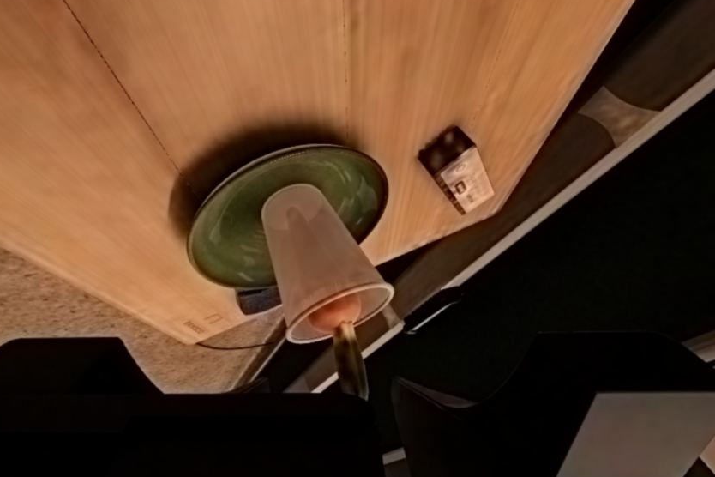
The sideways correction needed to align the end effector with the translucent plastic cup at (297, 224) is 2.6 centimeters to the left.
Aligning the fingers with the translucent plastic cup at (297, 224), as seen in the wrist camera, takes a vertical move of 1.8 centimeters up.
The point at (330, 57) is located 21.2 centimeters from the end effector's fingertips.
